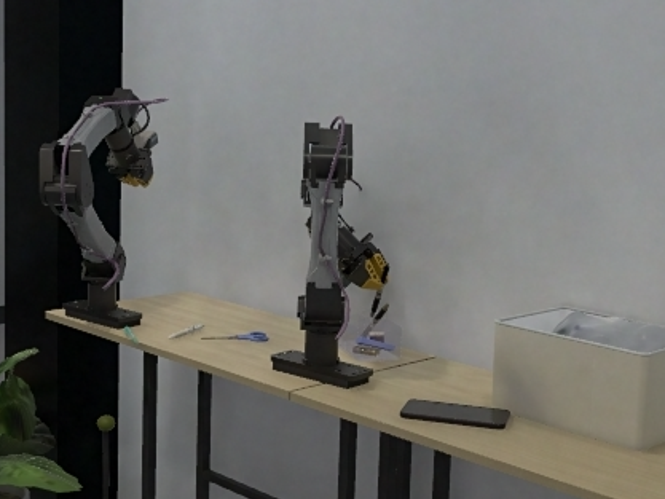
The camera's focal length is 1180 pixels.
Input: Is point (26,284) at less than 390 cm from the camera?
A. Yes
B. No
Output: A.
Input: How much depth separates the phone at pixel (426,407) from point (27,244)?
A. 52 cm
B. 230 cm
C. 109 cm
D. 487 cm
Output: C.
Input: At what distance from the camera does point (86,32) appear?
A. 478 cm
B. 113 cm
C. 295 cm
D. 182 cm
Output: C.
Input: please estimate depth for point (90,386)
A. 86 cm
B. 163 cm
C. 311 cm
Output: C.
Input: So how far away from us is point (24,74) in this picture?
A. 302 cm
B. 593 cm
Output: A.
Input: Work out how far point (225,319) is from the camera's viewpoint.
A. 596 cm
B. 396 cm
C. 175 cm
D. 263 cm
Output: D.
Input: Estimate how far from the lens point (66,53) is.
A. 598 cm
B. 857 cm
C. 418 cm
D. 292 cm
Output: D.
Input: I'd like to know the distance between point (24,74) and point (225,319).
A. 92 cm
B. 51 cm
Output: A.
